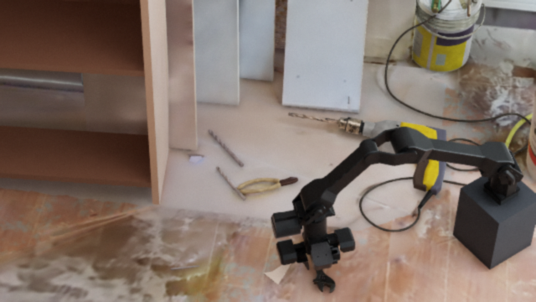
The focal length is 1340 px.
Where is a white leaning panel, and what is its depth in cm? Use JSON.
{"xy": [325, 85], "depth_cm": 370.6}
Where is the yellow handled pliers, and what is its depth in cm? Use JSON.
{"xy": [272, 187], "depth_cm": 352.5}
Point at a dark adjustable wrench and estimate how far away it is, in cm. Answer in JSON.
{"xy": [326, 282], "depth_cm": 330.8}
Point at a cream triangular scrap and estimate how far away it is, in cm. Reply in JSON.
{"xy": [275, 274], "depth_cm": 333.6}
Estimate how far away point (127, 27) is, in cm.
328.1
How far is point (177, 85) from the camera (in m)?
3.53
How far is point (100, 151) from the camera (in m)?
3.52
